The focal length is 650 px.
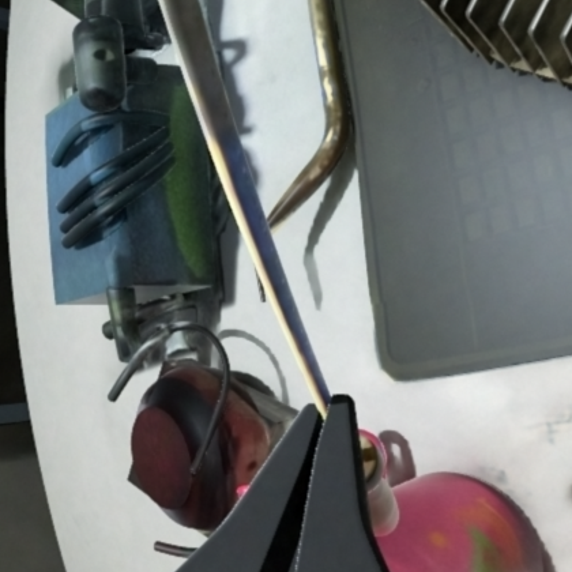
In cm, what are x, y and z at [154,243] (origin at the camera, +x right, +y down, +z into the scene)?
(-8.3, -2.6, 40.2)

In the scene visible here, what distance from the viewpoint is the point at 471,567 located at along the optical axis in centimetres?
25.5

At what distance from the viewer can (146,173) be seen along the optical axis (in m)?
0.385

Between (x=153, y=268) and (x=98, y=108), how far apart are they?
10.3 centimetres

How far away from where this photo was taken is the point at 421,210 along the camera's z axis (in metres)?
0.331

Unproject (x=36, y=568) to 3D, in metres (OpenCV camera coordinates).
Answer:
(-0.607, 0.654, 1.351)

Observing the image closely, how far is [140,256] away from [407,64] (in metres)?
0.194

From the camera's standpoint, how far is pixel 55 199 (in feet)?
1.472

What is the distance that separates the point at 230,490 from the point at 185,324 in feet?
0.349

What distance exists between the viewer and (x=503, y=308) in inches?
11.85

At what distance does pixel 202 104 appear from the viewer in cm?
4.9

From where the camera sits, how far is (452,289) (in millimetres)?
320

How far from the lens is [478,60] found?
30.6 centimetres
